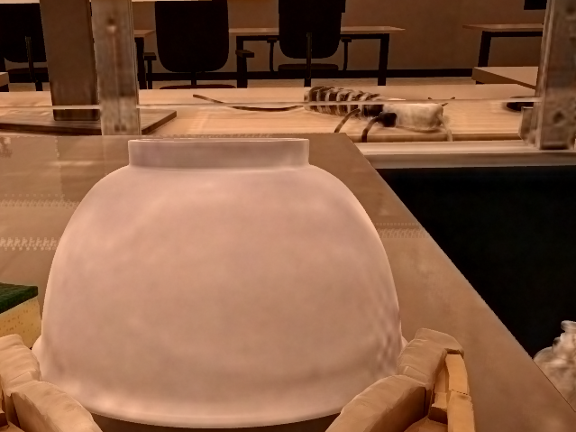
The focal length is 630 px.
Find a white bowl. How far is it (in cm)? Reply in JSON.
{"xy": [235, 297], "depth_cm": 15.9}
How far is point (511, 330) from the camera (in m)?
0.943
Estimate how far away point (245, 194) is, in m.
0.169
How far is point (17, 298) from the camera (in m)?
0.270
